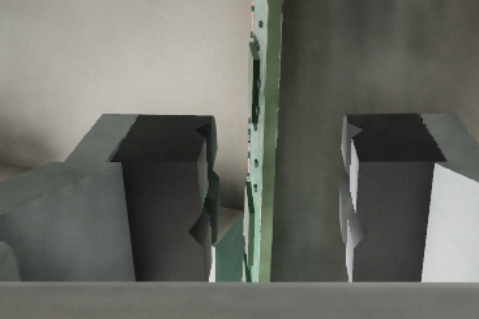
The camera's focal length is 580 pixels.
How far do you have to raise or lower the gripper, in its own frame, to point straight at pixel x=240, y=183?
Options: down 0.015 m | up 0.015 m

down 0.015 m

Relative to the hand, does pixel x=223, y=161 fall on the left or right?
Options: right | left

left

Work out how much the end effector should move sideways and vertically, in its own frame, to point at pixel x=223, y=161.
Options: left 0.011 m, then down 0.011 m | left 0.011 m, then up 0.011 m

left 0.011 m, then down 0.011 m

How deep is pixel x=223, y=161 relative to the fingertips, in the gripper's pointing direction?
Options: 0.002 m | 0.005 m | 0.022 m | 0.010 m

0.022 m

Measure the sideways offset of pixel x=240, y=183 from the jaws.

left 0.007 m

